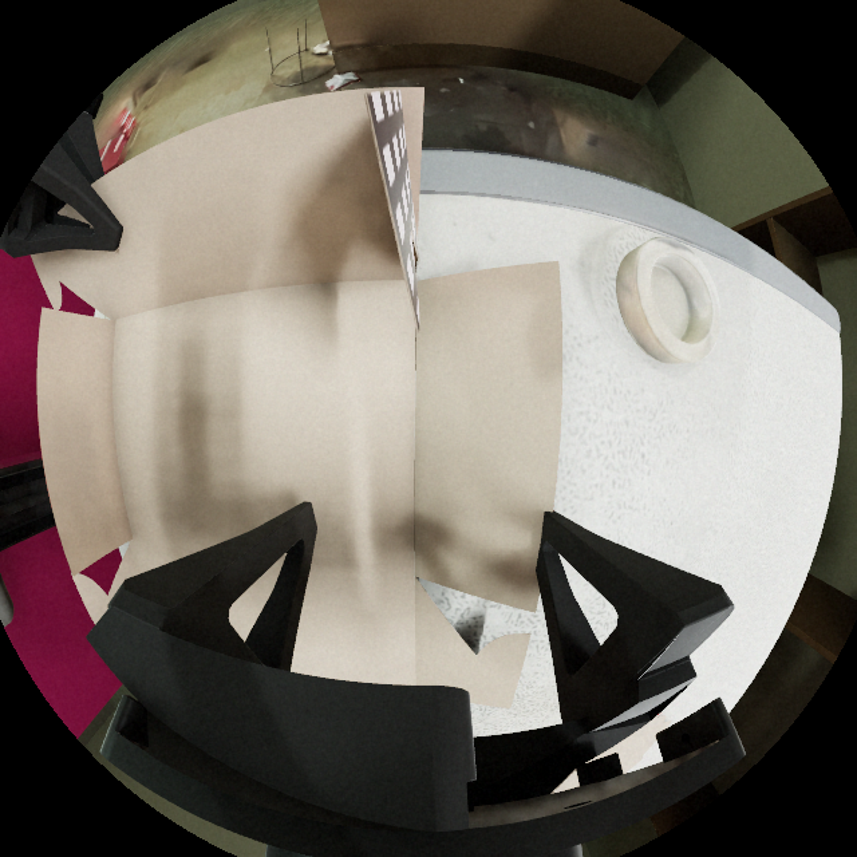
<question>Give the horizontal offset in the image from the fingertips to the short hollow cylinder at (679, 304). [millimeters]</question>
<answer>136mm right.</answer>
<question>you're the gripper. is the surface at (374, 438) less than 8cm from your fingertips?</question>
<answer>Yep.</answer>
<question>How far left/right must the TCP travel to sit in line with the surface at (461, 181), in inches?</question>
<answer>0.7in right.</answer>
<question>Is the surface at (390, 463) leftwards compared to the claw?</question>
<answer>Yep.</answer>
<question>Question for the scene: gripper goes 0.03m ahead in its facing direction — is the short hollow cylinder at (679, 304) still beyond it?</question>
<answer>Yep.</answer>
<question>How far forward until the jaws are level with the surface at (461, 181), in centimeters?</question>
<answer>Approximately 6.6cm.</answer>
